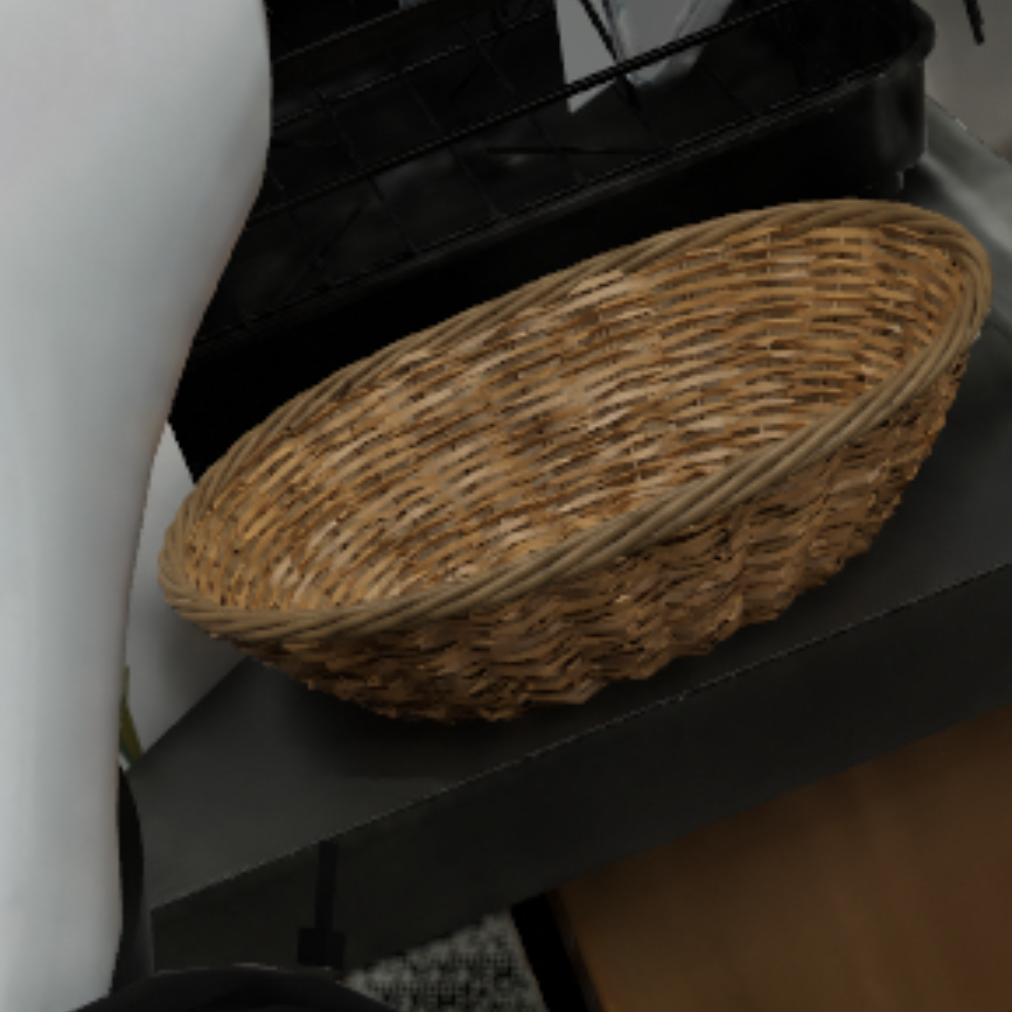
What's the z-distance of the brown wicker basket from the camera, in cm? Roughly 104.2 cm.
Can u tell how long the brown wicker basket is
(Unit: cm) Roughly 20.8 cm.
distance from camera to the black dish rack at <337, 50>, in cm? Roughly 107.4 cm.
Quick check: how far is the black dish rack at <337, 50> from the brown wicker basket at <639, 414>, in cm? Roughly 13.7 cm.
